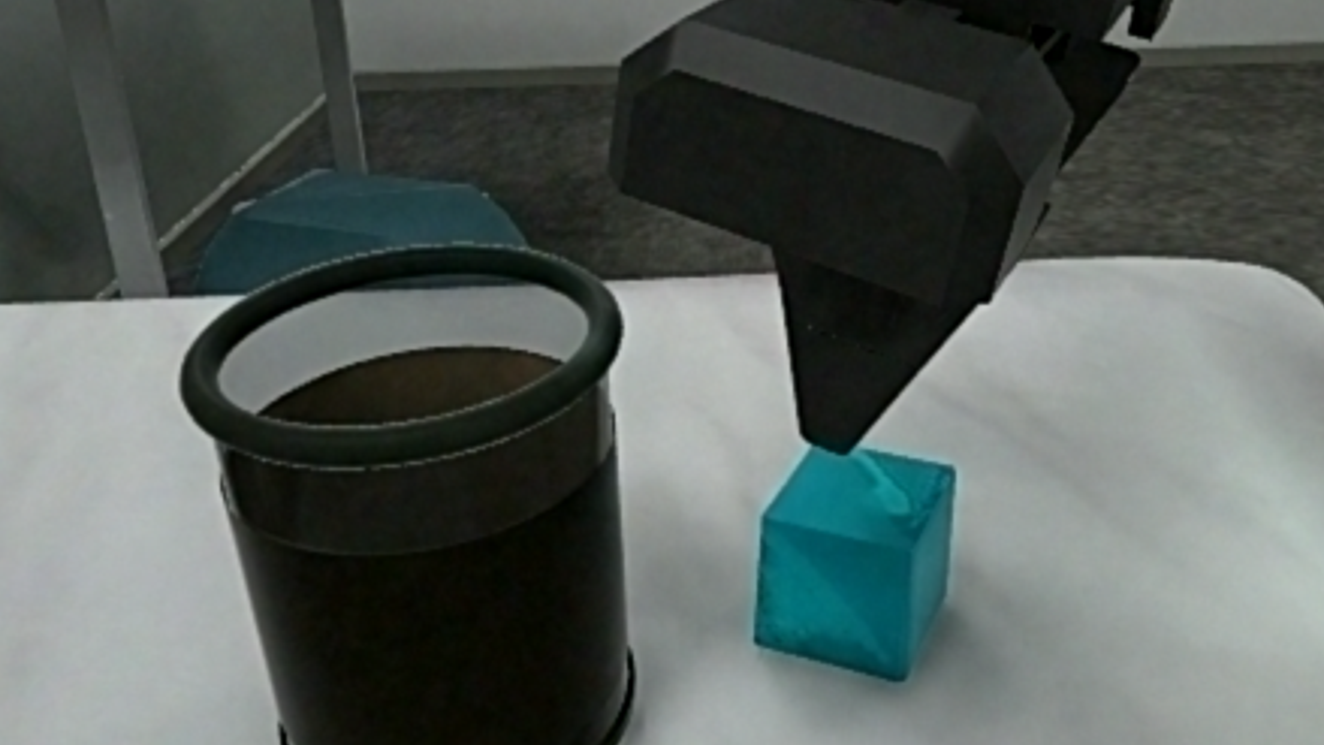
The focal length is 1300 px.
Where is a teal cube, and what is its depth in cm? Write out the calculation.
Location: (873, 604)
Endpoints: (832, 663), (874, 449)
Size in pixels = sqrt((874 - 832)^2 + (663 - 449)^2) = 218 px
Real size: about 5.3 cm
Depth = focal length * real size / size in pixels = 1300 * 5.3 / 218 = 31.6 cm
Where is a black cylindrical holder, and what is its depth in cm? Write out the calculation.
Location: (432, 595)
Endpoints: (247, 593), (621, 486)
Size in pixels = sqrt((621 - 247)^2 + (593 - 486)^2) = 389 px
Real size: about 7.9 cm
Depth = focal length * real size / size in pixels = 1300 * 7.9 / 389 = 26.4 cm
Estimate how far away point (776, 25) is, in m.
0.189
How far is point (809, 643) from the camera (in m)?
0.315
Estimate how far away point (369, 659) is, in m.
0.255
